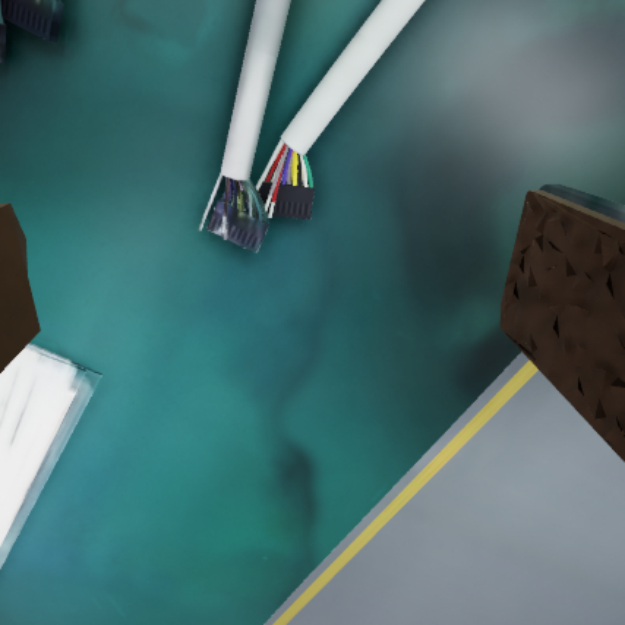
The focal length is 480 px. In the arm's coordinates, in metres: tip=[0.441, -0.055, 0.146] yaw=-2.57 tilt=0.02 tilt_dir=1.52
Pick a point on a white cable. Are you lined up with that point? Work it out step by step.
White cable: at (409, 0)
Going straight down, the gripper lands at: (273, 154)
Error right in the picture ≈ 0.050 m
Error up in the picture ≈ 0.054 m
Picture right, in the arm's axes = (cos(yaw), sin(yaw)) = (cos(-2.57), sin(-2.57)) = (-0.841, -0.541)
Picture up, in the arm's axes = (-sin(yaw), cos(yaw)) = (0.541, -0.841)
Move = error right × picture right + error up × picture up = 0.050 × (-0.841, -0.541) + 0.054 × (0.541, -0.841) = (-0.013, -0.072) m
New position = tip + move = (0.441, -0.055) + (-0.013, -0.072) = (0.428, -0.127) m
Distance to move = √((-0.013)² + (-0.072)²) = 0.073 m
Lined up (within 0.02 m)? 0.073 ≥ 0.02, so no
